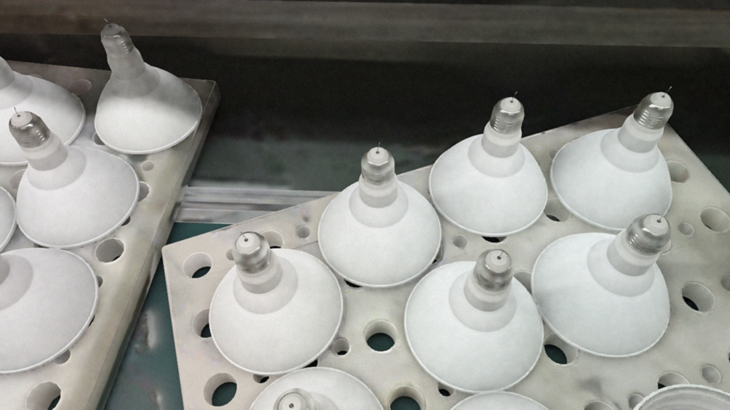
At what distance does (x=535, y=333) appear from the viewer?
434mm

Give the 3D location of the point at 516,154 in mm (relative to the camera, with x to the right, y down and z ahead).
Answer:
(139, -47, 486)

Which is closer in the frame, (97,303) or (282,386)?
(282,386)

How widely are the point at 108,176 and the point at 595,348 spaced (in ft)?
1.558

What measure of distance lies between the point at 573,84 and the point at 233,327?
0.528 meters

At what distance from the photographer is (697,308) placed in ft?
1.679

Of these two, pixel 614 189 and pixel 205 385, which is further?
pixel 614 189

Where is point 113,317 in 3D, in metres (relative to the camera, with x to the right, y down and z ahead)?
(-0.226, 0.101, 0.478)

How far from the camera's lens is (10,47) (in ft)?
2.485

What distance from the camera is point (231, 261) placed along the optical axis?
1.665 feet

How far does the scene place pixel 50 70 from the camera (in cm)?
65.6

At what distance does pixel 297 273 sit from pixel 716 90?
600 mm

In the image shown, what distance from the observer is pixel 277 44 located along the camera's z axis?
75.2 cm

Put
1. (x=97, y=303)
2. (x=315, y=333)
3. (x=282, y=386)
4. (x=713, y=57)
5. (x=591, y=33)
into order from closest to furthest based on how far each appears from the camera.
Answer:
(x=282, y=386) < (x=315, y=333) < (x=97, y=303) < (x=591, y=33) < (x=713, y=57)

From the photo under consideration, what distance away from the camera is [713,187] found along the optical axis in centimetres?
54.3

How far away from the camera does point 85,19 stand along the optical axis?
2.131 ft

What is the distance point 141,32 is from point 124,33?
0.492 ft
